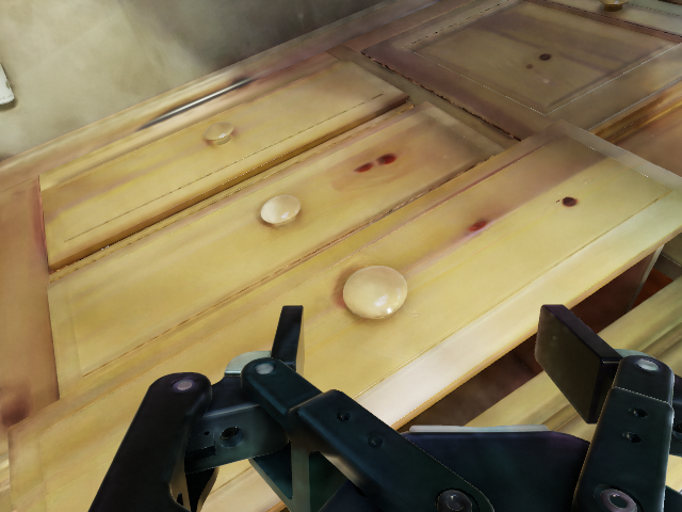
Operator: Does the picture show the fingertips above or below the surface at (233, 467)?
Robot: above
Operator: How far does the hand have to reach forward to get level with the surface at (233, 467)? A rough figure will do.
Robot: roughly 6cm
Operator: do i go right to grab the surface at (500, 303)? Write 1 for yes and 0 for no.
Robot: 1
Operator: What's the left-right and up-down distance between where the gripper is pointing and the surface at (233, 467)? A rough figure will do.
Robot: 9cm left / 13cm down
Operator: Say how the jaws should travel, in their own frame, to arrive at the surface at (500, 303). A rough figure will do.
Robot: 8cm right / 6cm down / 13cm forward
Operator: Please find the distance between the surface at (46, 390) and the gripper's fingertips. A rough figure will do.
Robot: roughly 42cm
